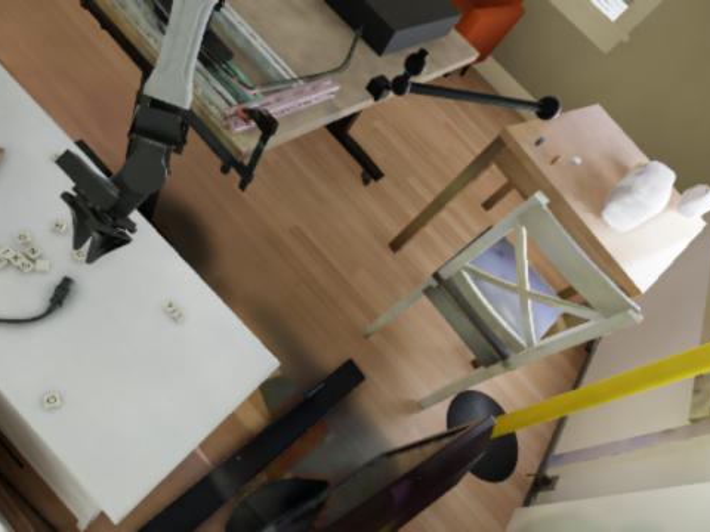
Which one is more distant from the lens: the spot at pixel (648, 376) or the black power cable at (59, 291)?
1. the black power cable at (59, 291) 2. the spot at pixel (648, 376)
2.

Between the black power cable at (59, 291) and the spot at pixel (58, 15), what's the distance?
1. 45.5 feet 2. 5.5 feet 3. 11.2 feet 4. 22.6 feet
2.

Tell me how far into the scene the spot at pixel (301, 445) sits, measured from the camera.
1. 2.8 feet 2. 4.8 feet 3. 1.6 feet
2.

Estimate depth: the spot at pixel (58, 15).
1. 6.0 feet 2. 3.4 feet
1.

